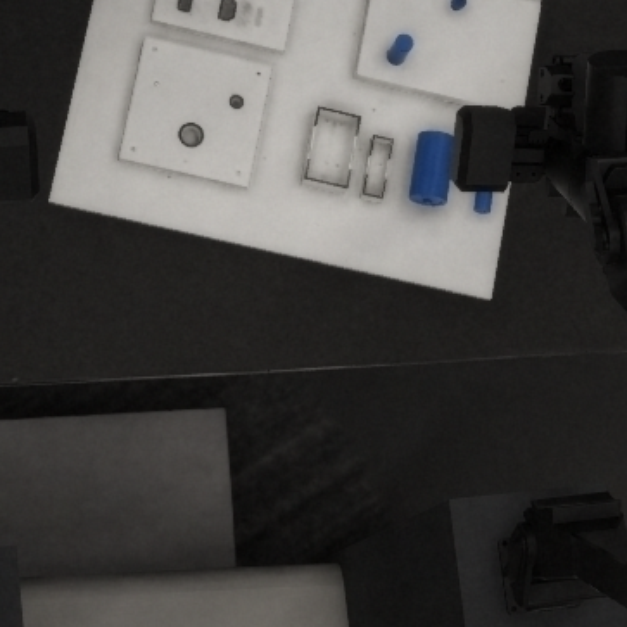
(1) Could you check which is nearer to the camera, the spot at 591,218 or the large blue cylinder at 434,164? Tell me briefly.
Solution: Pretty sure it's the spot at 591,218.
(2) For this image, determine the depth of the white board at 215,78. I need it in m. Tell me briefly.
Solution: It's roughly 1.72 m from the lens.
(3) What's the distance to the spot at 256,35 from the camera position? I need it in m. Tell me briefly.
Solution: 1.73 m from the camera.
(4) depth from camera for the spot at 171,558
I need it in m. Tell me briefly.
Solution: It's about 2.33 m away.
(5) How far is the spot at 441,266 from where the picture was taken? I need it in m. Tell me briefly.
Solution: About 1.73 m.
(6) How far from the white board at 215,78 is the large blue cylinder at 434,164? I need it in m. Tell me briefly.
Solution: 0.20 m or so.
